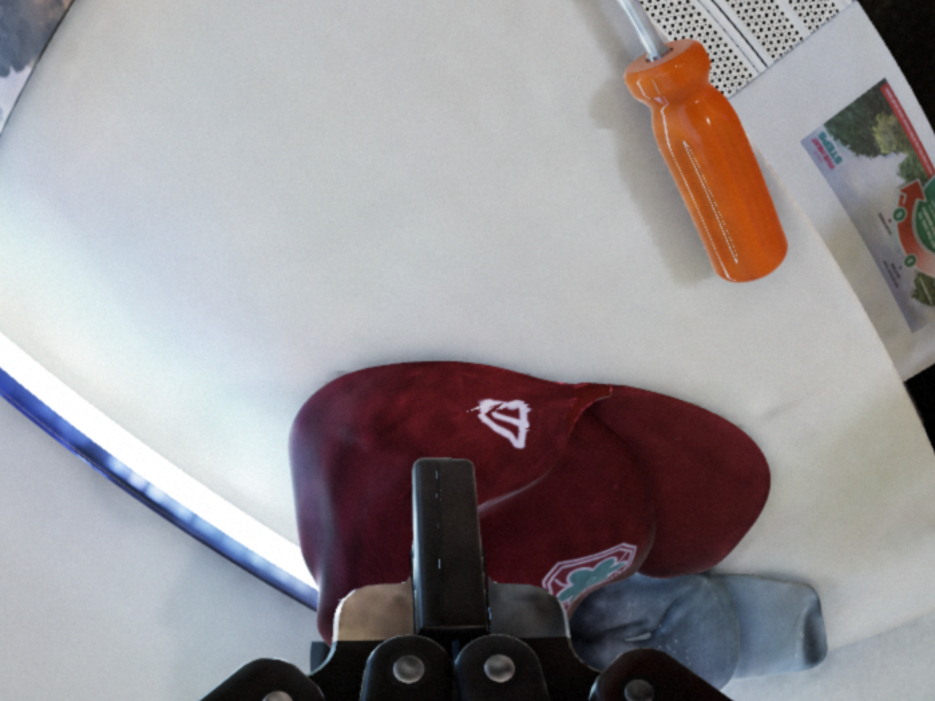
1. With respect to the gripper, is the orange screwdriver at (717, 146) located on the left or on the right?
For the orange screwdriver at (717, 146), it's right.
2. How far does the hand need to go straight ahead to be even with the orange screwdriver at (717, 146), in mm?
90 millimeters more.
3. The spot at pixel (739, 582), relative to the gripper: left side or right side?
Right for the spot at pixel (739, 582).
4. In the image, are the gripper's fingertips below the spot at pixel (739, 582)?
No.
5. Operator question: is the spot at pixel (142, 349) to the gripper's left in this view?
yes
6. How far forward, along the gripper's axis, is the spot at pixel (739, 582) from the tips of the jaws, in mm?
122 millimeters ahead.
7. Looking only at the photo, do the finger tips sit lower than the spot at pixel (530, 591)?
No.
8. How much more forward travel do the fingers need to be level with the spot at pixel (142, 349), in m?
Approx. 0.205 meters.
